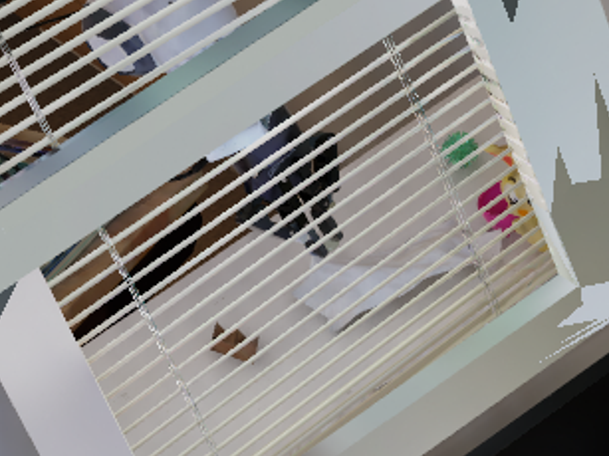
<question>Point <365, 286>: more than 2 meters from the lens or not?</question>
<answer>yes</answer>
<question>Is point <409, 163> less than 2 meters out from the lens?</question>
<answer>no</answer>
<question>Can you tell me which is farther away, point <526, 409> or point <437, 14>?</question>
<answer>point <437, 14></answer>
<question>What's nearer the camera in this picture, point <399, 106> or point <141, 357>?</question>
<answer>point <141, 357></answer>
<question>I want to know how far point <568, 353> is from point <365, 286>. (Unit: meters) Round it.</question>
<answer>0.3 meters</answer>
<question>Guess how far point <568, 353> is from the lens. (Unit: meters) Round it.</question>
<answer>3.0 meters</answer>
